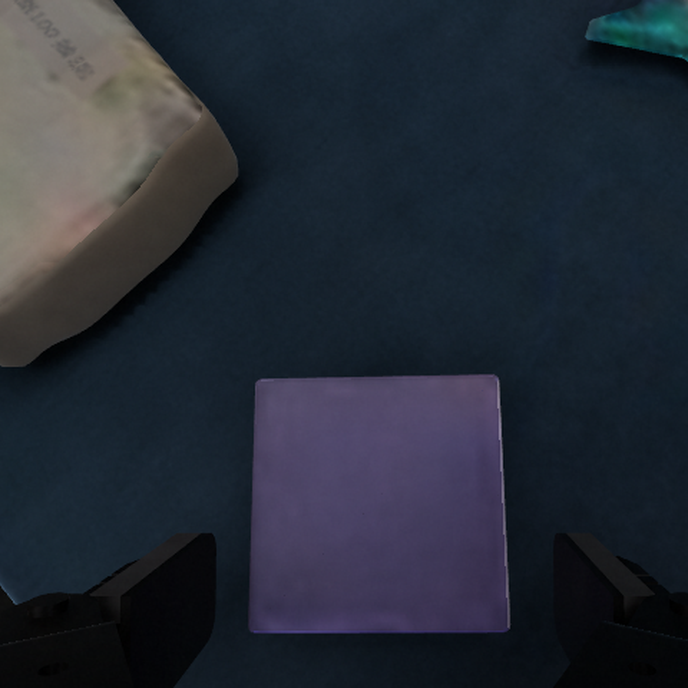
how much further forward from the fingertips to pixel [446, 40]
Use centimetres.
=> 7.2
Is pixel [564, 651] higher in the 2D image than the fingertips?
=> no
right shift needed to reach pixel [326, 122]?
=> no
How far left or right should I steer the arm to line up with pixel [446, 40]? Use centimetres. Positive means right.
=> 1.7
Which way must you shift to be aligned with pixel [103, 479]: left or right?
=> left
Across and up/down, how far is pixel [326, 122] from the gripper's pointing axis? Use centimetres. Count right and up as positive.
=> (-2.3, 12.6)
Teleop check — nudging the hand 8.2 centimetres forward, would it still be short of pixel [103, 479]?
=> no
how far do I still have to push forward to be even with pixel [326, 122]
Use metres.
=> 0.066
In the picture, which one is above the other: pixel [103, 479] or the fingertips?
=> pixel [103, 479]
